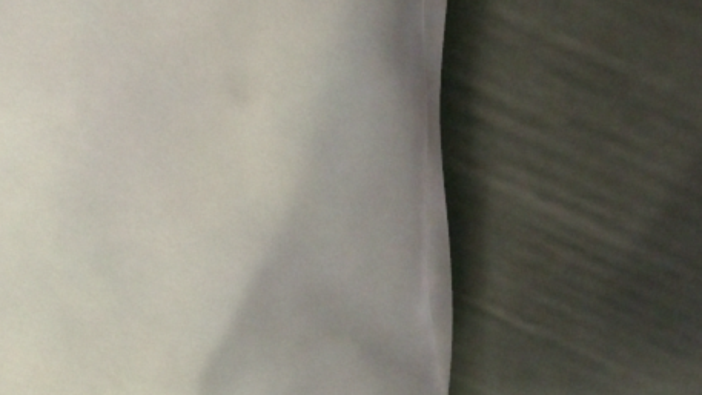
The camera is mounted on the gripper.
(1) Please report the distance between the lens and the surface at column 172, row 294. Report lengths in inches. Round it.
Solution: 6 inches.
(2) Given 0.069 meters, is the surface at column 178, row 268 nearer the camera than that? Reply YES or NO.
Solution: NO.
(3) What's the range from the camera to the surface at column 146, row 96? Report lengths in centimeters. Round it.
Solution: 14 centimeters.
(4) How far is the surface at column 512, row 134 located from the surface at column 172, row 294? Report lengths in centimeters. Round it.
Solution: 4 centimeters.
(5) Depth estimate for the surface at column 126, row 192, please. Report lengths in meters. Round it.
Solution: 0.15 meters.
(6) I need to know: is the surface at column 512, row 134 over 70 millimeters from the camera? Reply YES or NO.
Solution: YES.
